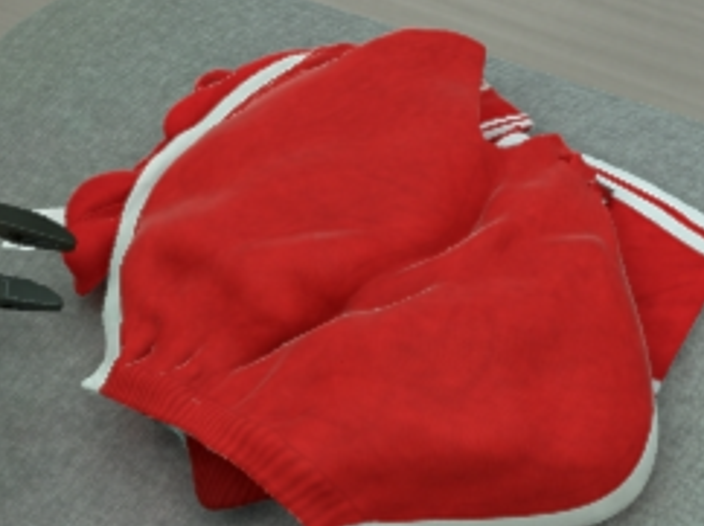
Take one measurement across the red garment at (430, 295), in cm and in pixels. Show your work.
Real size ≈ 22.8 cm
Endpoints: (96, 370), (619, 254)
Size in pixels = √((619 - 96)² + (370 - 254)²) = 536 px
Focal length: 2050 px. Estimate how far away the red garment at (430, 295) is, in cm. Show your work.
Depth = focal length × real size / size in pixels = 2050 × 22.8 / 536 = 87.2 cm
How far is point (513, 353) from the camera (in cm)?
83.0
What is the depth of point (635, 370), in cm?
85.4
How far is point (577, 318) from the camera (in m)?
0.845
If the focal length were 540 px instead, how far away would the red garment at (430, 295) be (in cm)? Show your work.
Depth = focal length × real size / size in pixels = 540 × 22.8 / 536 = 23.0 cm
